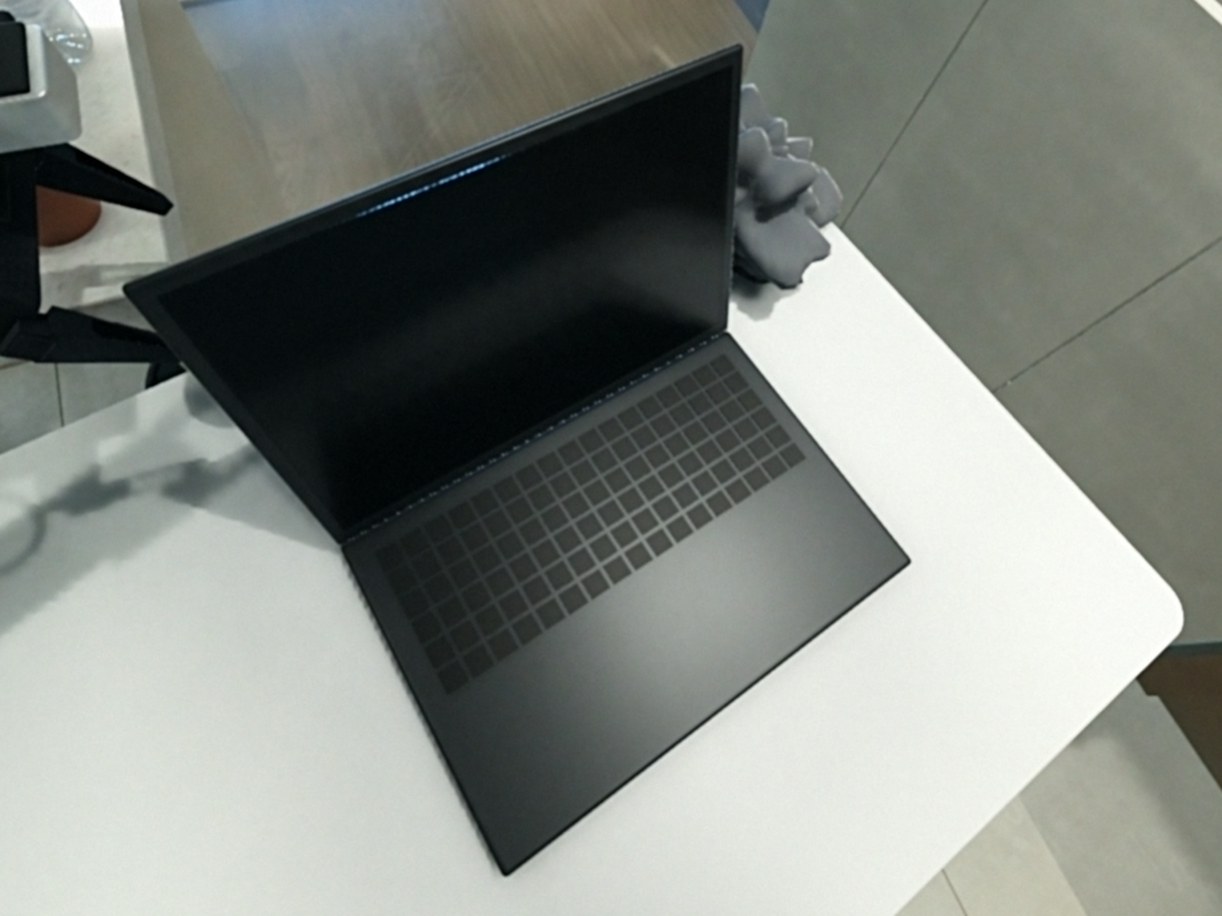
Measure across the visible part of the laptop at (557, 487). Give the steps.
Real span ~ 39.3 cm
Edge pixels: (430, 163), (663, 756)
Span in pixels = sqrt((663 - 430)**2 + (756 - 163)**2) = 637 px
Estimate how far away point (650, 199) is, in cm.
42.4
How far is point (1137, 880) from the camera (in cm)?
109.9
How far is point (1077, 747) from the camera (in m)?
1.18
